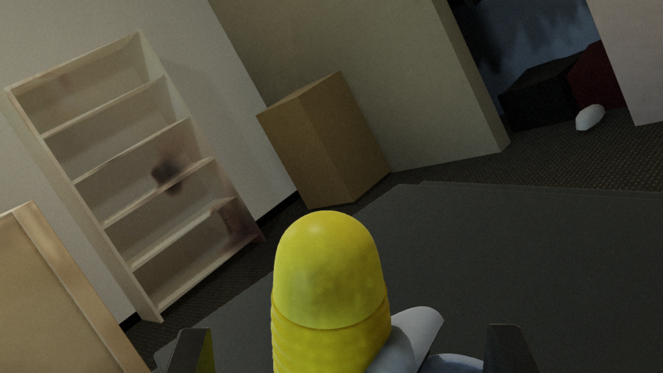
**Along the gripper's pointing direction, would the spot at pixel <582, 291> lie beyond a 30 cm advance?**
nope

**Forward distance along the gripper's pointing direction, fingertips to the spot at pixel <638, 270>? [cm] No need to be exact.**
12

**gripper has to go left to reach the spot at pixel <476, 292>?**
nope

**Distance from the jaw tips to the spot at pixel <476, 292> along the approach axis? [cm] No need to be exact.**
15

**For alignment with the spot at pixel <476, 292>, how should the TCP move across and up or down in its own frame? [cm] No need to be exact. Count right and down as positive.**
(7, 9)

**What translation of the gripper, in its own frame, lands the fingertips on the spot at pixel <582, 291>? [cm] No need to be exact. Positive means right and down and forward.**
(11, 7, 12)

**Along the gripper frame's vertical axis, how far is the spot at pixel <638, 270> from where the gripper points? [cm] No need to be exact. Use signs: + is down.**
6

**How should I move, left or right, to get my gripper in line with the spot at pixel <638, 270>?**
right

